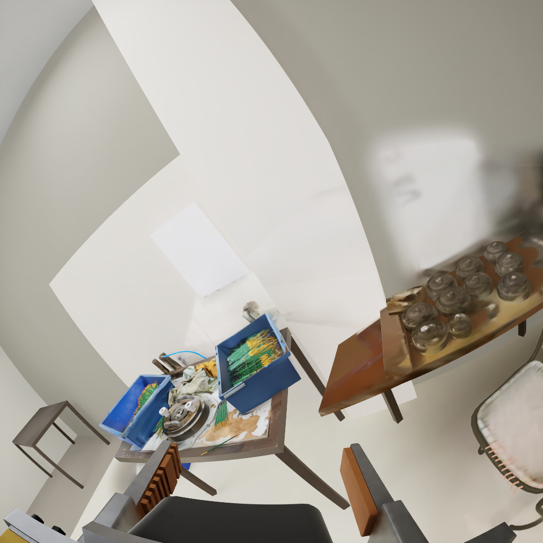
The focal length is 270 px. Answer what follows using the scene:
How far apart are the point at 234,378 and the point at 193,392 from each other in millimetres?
303

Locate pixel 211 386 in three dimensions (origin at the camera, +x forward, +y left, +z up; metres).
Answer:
(1.212, 0.288, -0.550)

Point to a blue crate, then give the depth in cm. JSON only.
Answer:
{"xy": [272, 384], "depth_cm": 95.9}

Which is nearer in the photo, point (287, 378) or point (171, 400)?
point (287, 378)

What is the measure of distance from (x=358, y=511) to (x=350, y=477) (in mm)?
15

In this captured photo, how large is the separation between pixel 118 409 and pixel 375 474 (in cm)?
162.6

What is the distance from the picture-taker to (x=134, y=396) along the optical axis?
134.8 cm

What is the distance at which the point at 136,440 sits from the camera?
3.330 ft

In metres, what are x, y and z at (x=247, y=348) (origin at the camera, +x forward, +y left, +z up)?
(1.208, 0.110, -0.348)

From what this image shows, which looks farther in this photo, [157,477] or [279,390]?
[279,390]

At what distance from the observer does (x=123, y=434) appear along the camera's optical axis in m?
0.97

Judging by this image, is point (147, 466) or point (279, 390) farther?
point (279, 390)

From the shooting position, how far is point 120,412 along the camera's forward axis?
48.67 inches

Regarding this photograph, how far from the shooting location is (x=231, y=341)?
1312 mm

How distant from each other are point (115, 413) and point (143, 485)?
158.3cm

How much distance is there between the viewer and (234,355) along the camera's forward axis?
1.22 m

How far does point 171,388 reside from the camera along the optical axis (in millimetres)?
1289

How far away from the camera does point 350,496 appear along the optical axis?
74mm
